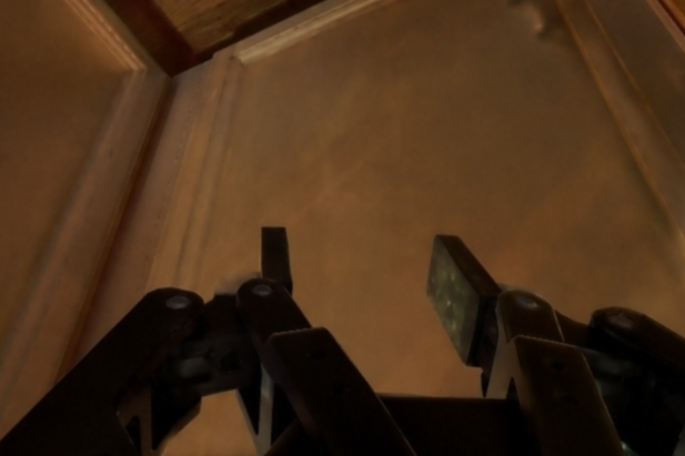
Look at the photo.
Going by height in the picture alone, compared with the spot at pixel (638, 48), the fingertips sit lower.
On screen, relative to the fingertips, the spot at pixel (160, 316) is lower.
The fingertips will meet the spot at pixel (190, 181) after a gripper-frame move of 10.2 cm left, 9.0 cm down and 35.4 cm forward.
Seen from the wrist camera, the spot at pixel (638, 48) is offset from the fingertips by 21.9 cm right.
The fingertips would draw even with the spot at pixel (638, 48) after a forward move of 20.3 cm.
